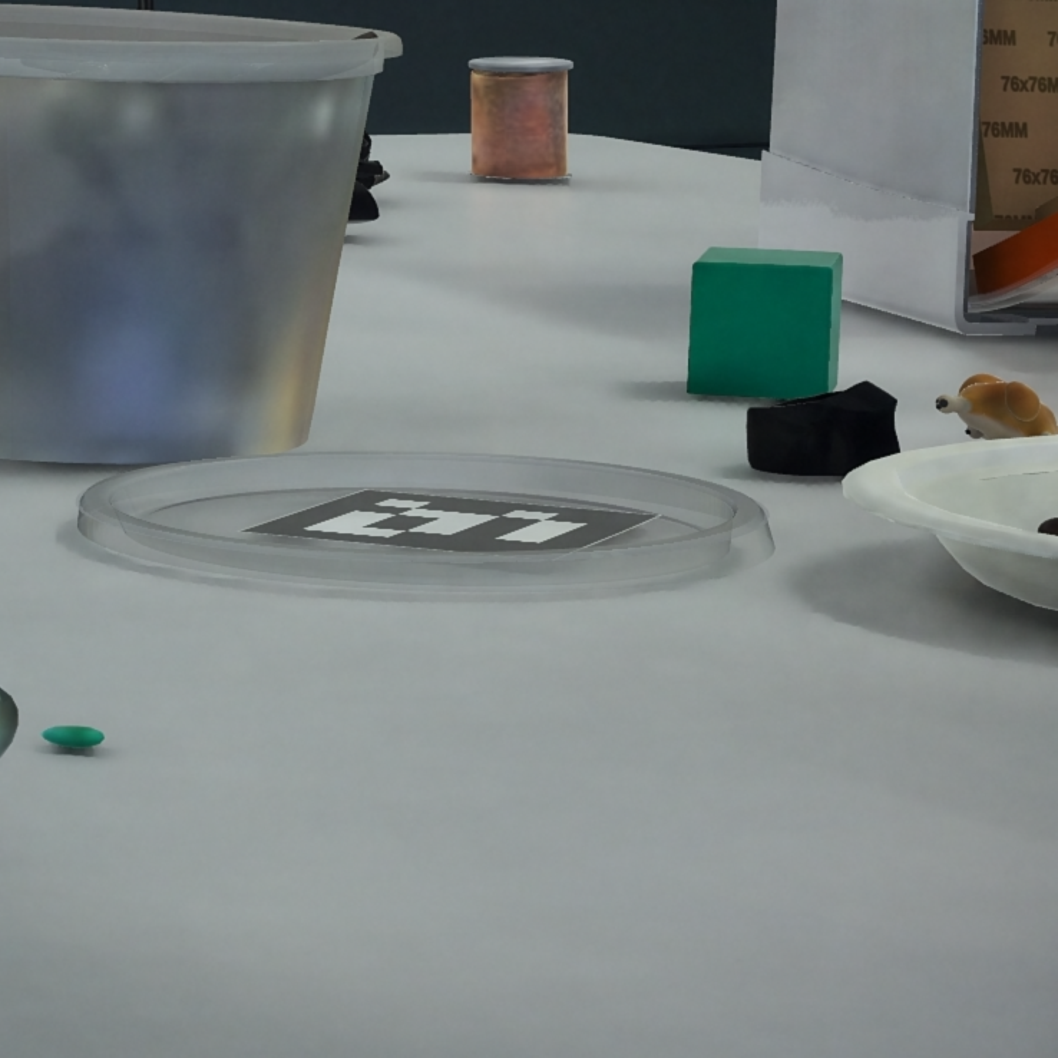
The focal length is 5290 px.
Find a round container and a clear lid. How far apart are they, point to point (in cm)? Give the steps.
Round container: pixel (50, 207), depth ≈ 94.6 cm
Clear lid: pixel (369, 508), depth ≈ 91.5 cm
Gap across the image ≈ 7.8 cm
Depth gap = 94.6 - 91.5 = 3.1 cm
Straight-line distance = sqrt(gap across the image^2 + depth gap^2) = sqrt(7.8^2 + 3.1^2) = 8.4 cm
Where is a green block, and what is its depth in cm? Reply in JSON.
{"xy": [737, 351], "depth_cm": 109.2}
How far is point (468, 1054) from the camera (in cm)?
55.6
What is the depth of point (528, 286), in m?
1.296
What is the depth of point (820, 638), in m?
0.814
